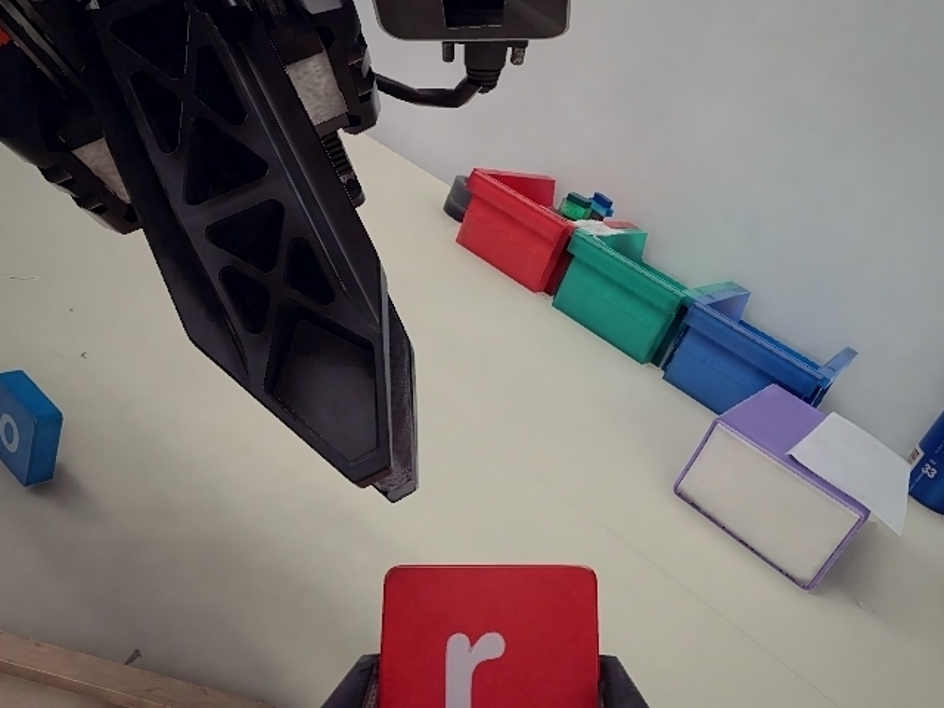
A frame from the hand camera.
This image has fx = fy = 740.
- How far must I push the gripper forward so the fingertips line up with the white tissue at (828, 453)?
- 0.266 meters
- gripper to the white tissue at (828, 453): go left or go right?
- right
